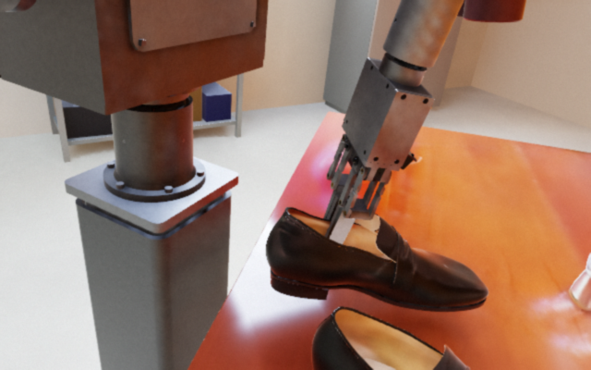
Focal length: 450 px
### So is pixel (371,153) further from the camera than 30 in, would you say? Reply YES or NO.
NO

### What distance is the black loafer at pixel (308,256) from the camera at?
Maybe 18.6 in.

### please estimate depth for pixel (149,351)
Somewhere near 25.6 in.

